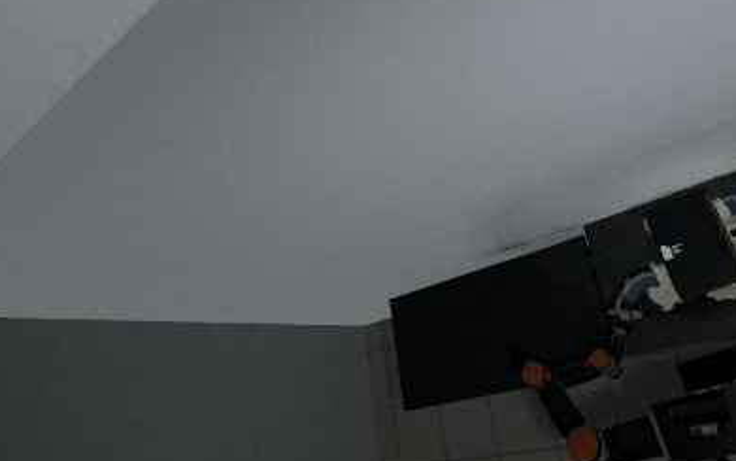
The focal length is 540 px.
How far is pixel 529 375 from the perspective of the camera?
2013mm

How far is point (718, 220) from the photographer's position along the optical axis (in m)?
1.950

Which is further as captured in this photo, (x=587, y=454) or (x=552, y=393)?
(x=552, y=393)

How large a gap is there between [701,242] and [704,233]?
0.133 feet

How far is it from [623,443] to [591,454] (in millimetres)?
114

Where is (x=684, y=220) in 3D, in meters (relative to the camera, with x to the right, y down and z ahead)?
(1.291, -0.039, 2.040)

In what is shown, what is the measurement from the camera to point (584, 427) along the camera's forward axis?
1825 mm

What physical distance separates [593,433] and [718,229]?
3.053 ft

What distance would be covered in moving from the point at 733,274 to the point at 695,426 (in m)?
0.773

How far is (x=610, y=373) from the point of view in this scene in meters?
1.913

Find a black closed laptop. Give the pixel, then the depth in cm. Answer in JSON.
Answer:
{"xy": [704, 235], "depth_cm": 197.8}

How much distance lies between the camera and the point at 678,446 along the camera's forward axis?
157.1 cm

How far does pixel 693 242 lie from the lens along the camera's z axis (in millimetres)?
2004

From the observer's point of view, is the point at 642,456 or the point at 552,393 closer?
the point at 642,456

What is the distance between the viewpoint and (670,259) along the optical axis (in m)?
2.057

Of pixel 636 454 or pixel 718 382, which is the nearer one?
pixel 636 454

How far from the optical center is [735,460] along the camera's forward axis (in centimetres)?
167.5

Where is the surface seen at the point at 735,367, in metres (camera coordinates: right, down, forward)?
(1.590, 0.597, 2.166)
